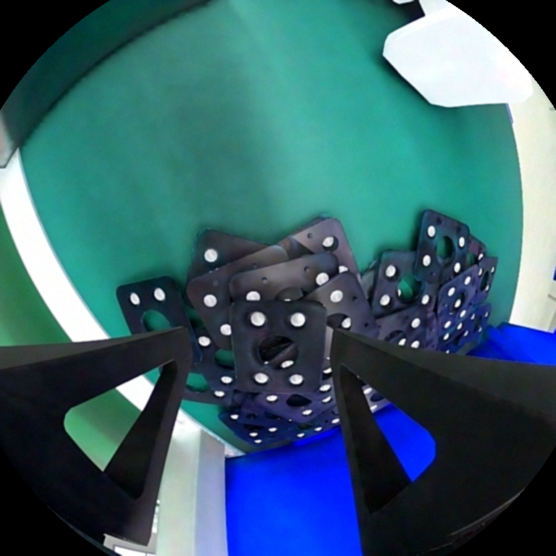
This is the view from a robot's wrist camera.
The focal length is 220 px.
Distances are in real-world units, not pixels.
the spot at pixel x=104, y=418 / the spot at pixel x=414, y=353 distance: 29 cm
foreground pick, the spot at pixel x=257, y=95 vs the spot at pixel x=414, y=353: the spot at pixel x=414, y=353
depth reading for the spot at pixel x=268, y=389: 11 cm
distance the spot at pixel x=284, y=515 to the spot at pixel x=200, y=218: 24 cm
